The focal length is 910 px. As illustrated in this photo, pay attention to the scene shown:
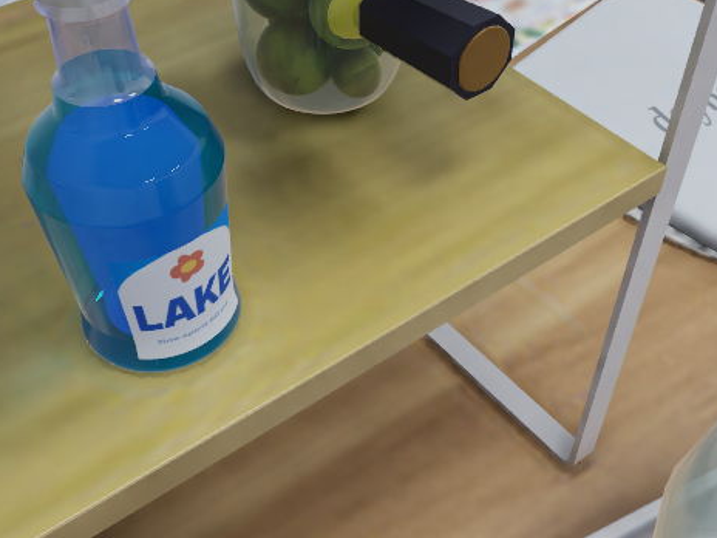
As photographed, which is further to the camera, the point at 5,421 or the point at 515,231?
the point at 515,231

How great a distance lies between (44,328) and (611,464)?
0.857 ft

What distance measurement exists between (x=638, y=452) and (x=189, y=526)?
19.7 cm

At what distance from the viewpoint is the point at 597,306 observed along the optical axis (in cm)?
45.9

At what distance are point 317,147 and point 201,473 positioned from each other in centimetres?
17.9

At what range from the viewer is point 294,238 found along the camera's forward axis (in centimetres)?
24.9

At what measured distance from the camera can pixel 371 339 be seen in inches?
8.82

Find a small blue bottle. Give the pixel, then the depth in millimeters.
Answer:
[135, 192], 177 millimeters

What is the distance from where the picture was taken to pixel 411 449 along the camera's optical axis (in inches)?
15.76

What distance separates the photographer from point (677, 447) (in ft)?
1.311

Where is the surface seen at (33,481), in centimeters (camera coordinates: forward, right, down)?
(19.6, -7.1, 4.6)

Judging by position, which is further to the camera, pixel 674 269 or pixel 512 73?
pixel 674 269

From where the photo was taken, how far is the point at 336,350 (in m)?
0.222

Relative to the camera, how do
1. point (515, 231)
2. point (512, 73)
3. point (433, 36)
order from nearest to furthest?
point (433, 36), point (515, 231), point (512, 73)

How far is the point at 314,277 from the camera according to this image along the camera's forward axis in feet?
0.784

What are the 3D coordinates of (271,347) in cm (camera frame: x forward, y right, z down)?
(22.2, -2.1, 1.9)

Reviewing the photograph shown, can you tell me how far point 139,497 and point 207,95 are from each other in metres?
0.144

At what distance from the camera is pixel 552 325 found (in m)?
0.451
